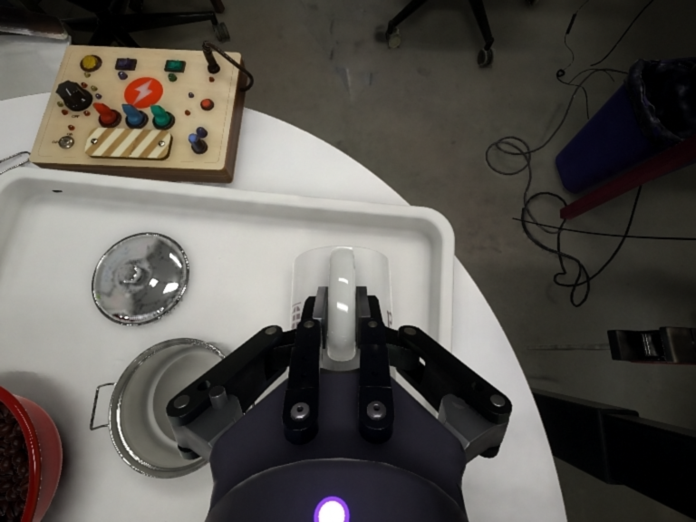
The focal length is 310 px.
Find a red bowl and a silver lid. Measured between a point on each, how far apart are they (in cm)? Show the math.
Red bowl: pixel (31, 425), depth ≈ 22.0 cm
Silver lid: pixel (153, 290), depth ≈ 29.2 cm
Offset in the image plane ≈ 9.8 cm
Depth offset = 29.2 - 22.0 = 7.2 cm
Total distance = sqrt(offset in the image plane^2 + depth offset^2) = sqrt(9.8^2 + 7.2^2) = 12.2 cm
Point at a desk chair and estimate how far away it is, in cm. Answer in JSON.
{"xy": [478, 6], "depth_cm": 123.9}
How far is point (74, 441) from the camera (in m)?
0.268
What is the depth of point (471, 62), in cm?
131.6
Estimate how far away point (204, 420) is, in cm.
11.5
